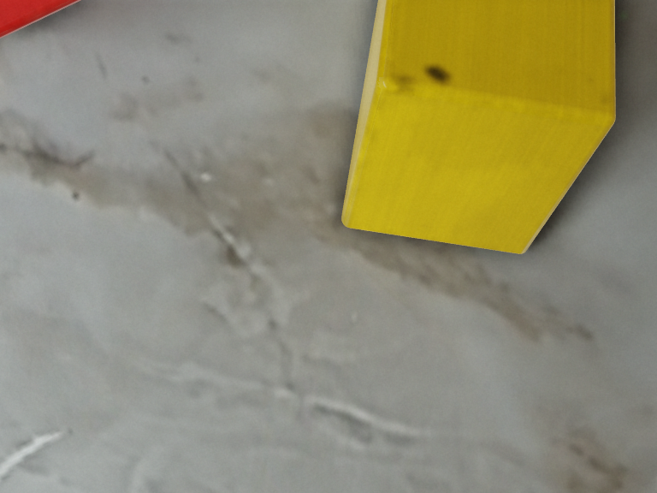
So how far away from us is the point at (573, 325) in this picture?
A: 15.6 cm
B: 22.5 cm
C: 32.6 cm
A

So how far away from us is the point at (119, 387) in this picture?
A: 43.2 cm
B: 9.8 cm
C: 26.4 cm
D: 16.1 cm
D

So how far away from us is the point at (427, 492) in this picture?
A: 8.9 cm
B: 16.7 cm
B

